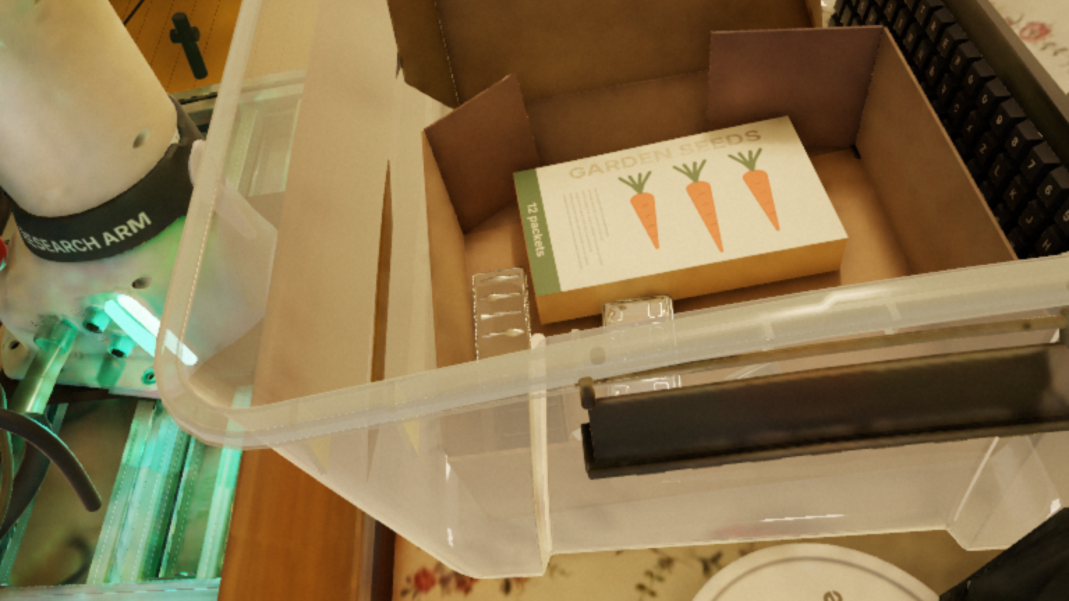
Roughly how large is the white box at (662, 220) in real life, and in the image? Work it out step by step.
True size ≈ 18.8 cm
Opposite edges: (525, 246), (824, 190)
Size in the image = √((824 − 525)² + (246 − 190)²) = 304 px
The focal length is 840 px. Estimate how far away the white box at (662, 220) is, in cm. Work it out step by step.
Depth = focal length × true size ÷ size in the image = 840 × 18.8 ÷ 304 = 51.9 cm
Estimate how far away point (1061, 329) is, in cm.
20.9
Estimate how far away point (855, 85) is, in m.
0.536
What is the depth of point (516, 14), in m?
0.615
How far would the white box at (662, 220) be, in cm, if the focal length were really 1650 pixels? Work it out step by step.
Depth = focal length × true size ÷ size in the image = 1650 × 18.8 ÷ 304 = 102.0 cm
